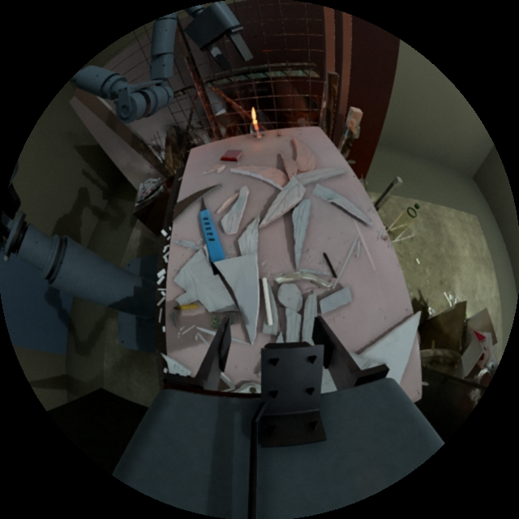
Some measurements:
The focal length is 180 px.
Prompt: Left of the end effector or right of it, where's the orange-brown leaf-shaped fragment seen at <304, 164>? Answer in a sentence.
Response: Measured against the claw, the orange-brown leaf-shaped fragment seen at <304, 164> lies right.

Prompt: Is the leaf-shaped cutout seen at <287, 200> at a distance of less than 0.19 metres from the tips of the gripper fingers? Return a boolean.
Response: False

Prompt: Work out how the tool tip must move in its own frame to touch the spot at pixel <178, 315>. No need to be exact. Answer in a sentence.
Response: It's 17 centimetres to the left, 6 centimetres down and 12 centimetres forward in the gripper's frame.

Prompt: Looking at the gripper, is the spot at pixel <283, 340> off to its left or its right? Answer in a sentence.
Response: With the gripper as reference, the spot at pixel <283, 340> sits to the right.

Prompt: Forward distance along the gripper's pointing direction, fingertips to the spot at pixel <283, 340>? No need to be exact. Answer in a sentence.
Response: The remaining forward travel before the fingers are even with the spot at pixel <283, 340> is 8 centimetres.

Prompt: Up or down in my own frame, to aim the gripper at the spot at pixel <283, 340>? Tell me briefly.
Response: You'd move down.

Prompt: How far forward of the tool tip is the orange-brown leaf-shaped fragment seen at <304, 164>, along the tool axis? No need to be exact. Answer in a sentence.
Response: Ignoring sideways offset, the orange-brown leaf-shaped fragment seen at <304, 164> is ahead of the fingertips along the tool axis by 28 centimetres.

